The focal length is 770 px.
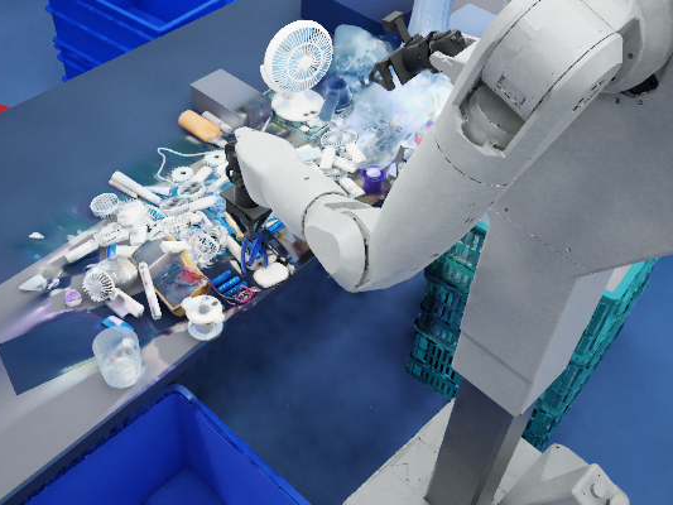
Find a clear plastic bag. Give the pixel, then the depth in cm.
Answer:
(410,105), 188.8 cm

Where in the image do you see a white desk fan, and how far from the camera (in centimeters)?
(291, 104), 196.8 centimeters

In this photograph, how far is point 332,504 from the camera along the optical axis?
2.077 m

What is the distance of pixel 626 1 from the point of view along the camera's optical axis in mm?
752

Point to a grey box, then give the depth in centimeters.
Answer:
[211,95], 192.9 centimeters

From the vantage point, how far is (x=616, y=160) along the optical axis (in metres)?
0.926

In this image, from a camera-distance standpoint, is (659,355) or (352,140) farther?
(659,355)

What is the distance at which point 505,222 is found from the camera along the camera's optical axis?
3.670 ft

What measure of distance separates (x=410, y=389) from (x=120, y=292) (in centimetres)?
109.9

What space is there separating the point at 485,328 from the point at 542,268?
0.205 m

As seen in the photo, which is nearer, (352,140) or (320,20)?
(352,140)

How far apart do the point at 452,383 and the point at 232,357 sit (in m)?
0.678

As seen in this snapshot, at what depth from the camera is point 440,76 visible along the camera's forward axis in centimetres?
209.0

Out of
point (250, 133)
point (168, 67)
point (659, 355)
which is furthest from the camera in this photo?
point (659, 355)

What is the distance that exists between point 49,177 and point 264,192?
29.32 inches

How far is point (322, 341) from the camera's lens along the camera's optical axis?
2446mm

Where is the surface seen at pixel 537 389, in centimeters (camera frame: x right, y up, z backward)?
(35.2, -24.0, -134.2)

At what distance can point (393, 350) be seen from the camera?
2437 millimetres

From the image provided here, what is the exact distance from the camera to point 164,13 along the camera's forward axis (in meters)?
3.072

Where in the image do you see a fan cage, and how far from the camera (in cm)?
[115, 201], 171.1 cm

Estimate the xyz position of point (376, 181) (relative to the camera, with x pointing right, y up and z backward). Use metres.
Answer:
(0.094, 0.165, -1.773)

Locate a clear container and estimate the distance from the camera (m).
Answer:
[107, 346], 1.419 m
